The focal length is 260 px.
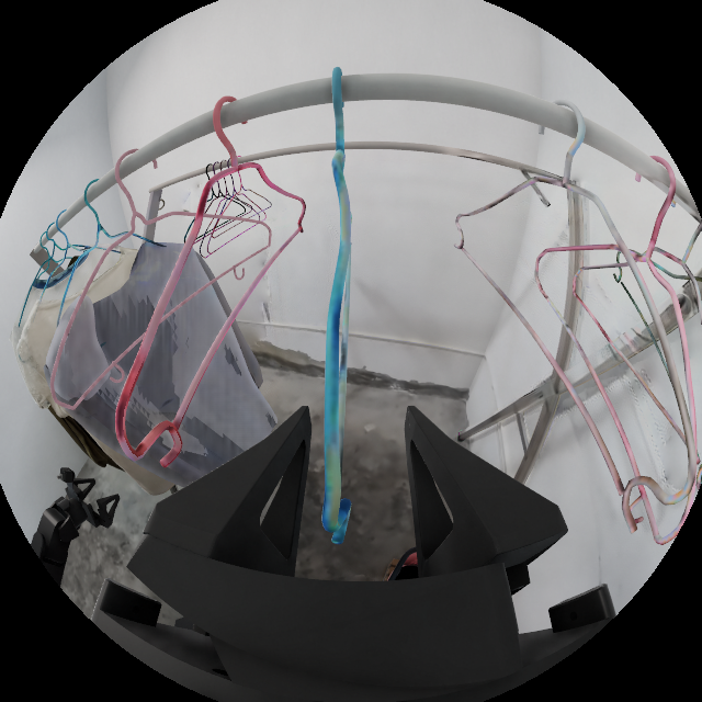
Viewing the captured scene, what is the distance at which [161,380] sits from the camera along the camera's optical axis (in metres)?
0.327

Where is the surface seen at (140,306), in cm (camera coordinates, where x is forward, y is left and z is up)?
(29.0, 31.1, 6.6)

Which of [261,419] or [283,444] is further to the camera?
[261,419]

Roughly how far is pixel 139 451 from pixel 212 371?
1.366ft

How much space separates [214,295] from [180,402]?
21.1 centimetres

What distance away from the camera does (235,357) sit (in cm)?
54.1

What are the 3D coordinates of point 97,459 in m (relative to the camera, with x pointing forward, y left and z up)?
(0.414, 0.693, -0.295)

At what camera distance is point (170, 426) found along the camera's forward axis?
0.392ft

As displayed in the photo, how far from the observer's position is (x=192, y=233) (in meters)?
0.129

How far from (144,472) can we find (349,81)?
810 millimetres

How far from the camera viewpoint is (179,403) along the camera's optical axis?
36.8cm

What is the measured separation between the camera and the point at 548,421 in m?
0.528

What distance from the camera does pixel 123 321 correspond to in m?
0.266

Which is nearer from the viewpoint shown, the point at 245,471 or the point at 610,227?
the point at 245,471

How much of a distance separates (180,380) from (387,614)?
0.444 metres

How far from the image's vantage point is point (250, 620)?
2.2cm
